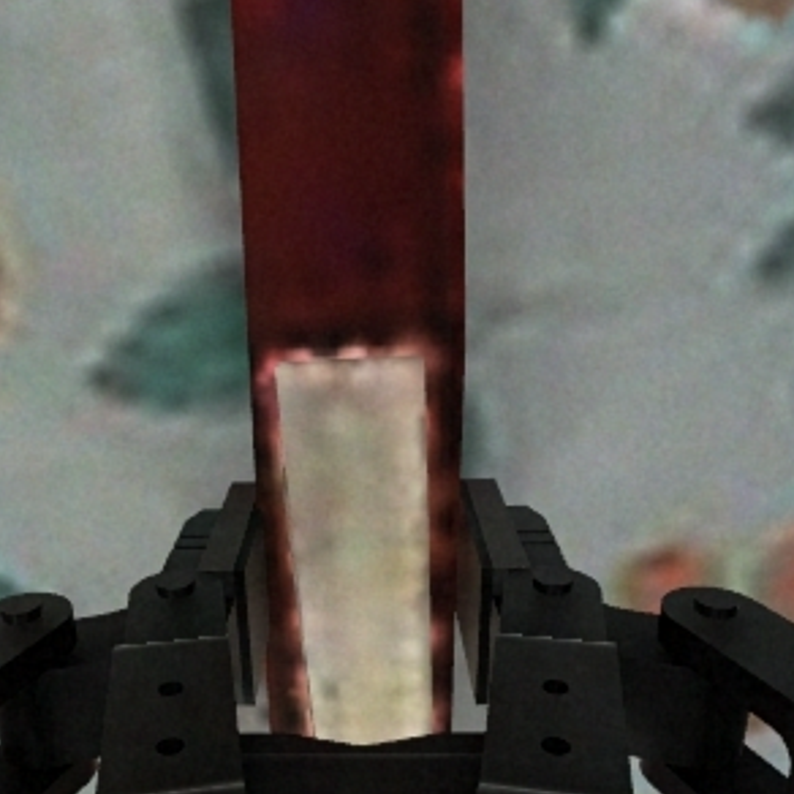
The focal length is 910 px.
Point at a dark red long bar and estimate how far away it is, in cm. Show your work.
Location: (338, 172)
Edge pixels: (247, 310), (464, 307)
Span in the image = √((464 − 247)² + (310 − 307)²) = 217 px
Physical span ≈ 3.1 cm
Depth = focal length × physical span / span in the image = 910 × 3.1 / 217 = 13.0 cm
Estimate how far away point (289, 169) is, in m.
0.12
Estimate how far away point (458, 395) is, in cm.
13.4
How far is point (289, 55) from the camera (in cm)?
11.5
